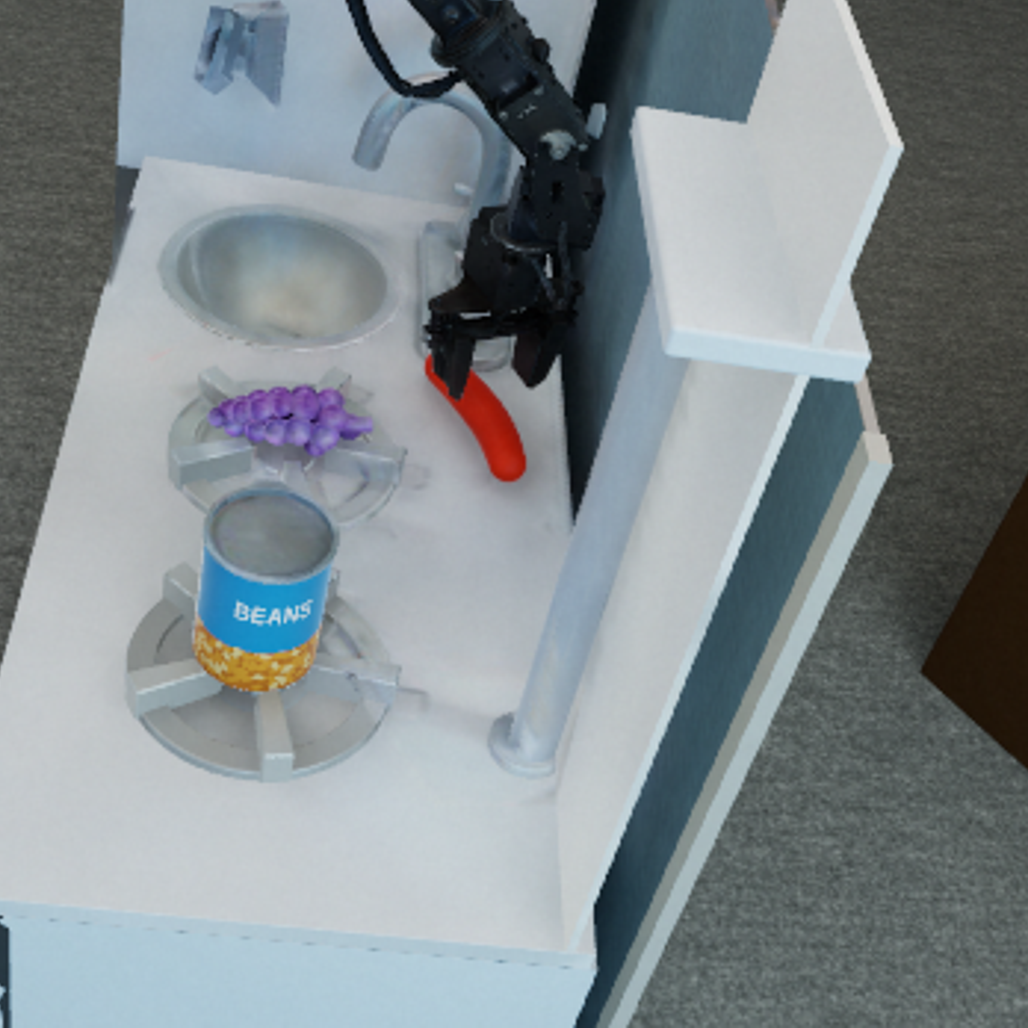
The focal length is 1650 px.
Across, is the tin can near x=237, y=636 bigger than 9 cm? nope
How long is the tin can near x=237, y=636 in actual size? 10.1 cm
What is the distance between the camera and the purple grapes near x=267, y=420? 92.6 cm
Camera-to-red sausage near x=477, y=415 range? 98.0 cm
